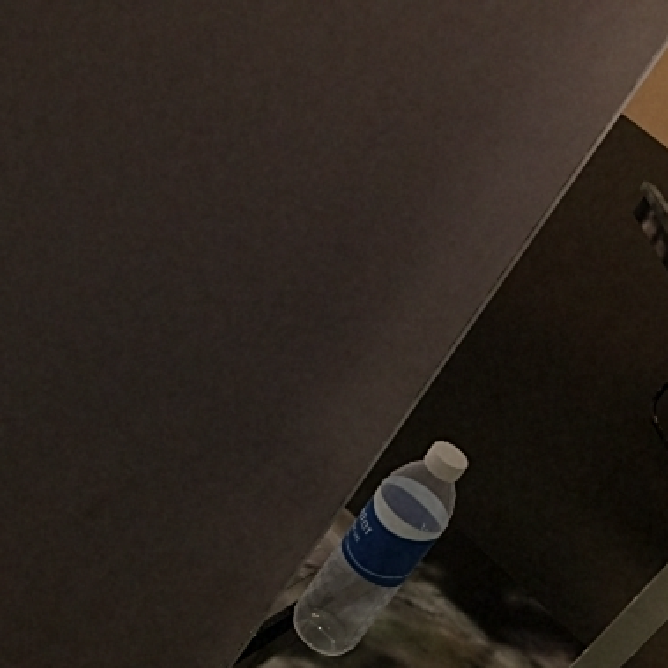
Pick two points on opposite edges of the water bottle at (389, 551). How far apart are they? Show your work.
Actual size ≈ 5.9 cm
Opposite edges: (352, 524), (414, 570)
Apparent size = √((414 − 352)² + (570 − 524)²) = 77 px
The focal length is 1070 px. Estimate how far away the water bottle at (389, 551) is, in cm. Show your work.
Depth = focal length × actual size / apparent size = 1070 × 5.9 / 77 = 82.0 cm
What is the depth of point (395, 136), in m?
0.397
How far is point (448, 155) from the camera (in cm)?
44.4
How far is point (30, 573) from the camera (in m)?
0.430
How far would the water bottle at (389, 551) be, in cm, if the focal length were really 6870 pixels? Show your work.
Depth = focal length × actual size / apparent size = 6870 × 5.9 / 77 = 526.4 cm
